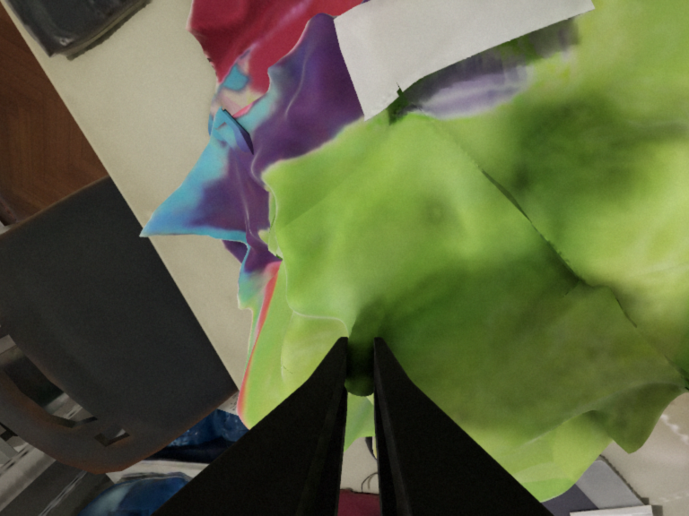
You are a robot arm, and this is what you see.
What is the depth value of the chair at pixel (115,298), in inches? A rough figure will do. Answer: 21 in
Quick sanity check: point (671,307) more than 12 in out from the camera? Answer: no
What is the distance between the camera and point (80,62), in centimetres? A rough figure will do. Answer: 40 cm
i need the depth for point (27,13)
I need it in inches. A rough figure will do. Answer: 14 in
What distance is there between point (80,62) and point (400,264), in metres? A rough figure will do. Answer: 0.48 m
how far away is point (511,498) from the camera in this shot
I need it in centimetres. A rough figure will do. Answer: 4 cm
